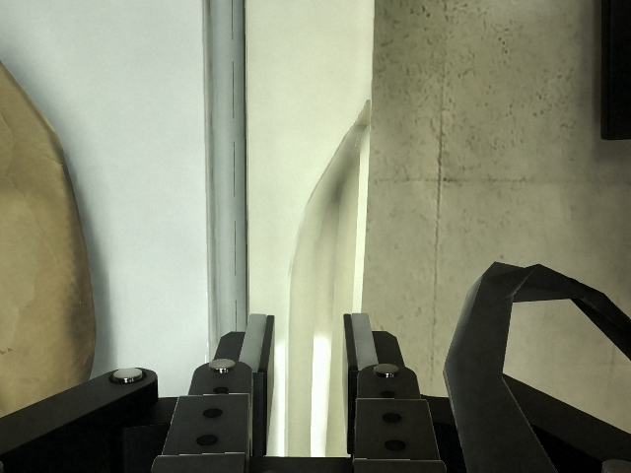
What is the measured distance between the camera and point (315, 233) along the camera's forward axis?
0.768 feet

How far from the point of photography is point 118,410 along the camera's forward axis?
0.12 metres

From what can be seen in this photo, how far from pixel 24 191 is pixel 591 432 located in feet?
0.45

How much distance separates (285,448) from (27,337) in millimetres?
91

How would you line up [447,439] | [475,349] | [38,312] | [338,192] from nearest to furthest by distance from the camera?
[475,349] → [447,439] → [38,312] → [338,192]

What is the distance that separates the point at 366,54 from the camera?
192 mm

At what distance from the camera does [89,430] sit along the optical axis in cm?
11.5

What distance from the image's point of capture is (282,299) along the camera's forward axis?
0.669ft

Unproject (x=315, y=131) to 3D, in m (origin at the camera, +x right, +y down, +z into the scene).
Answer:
(0.000, -0.031, 0.196)

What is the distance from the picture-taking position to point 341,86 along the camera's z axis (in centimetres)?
19.4

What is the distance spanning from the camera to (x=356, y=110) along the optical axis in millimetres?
195

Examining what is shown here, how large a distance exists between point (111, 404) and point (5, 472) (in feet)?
0.07

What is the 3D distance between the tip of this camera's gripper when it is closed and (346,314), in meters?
0.01

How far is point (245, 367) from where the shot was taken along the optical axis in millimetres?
137

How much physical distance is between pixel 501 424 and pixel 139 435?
0.354 ft

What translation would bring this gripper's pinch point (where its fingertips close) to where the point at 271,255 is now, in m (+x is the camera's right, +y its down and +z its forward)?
(-0.011, -0.025, 0.021)

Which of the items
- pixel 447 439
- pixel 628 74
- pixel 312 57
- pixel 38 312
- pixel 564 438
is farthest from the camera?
pixel 628 74

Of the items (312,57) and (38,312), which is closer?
(38,312)

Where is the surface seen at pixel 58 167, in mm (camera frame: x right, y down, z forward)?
(-70, -19, 178)

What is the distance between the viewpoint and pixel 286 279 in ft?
0.67

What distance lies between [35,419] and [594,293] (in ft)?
0.30

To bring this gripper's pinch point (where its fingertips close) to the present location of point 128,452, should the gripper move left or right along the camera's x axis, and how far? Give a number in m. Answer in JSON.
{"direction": "left", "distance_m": 0.033}

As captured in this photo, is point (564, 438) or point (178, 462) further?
point (564, 438)

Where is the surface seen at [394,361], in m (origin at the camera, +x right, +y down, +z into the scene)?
(0.019, 0.029, 0.154)

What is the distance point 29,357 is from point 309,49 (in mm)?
113

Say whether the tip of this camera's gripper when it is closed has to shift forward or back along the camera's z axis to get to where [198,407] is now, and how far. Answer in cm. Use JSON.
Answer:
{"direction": "back", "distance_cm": 7.4}
